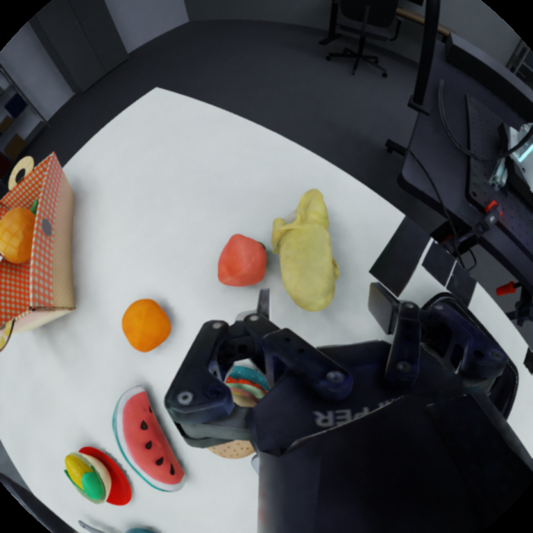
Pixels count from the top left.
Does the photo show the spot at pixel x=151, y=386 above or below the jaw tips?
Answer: below
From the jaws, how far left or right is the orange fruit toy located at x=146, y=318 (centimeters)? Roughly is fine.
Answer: left by 16 centimeters
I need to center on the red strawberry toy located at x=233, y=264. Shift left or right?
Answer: left
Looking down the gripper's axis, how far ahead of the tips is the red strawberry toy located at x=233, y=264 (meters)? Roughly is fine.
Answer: approximately 0.05 meters
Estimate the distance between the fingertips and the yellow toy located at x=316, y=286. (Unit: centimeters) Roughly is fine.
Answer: approximately 2 centimeters
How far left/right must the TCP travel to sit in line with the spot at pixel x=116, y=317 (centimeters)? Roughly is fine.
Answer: left by 24 centimeters
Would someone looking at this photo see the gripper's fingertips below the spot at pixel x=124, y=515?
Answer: no
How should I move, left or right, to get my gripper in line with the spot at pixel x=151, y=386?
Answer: left
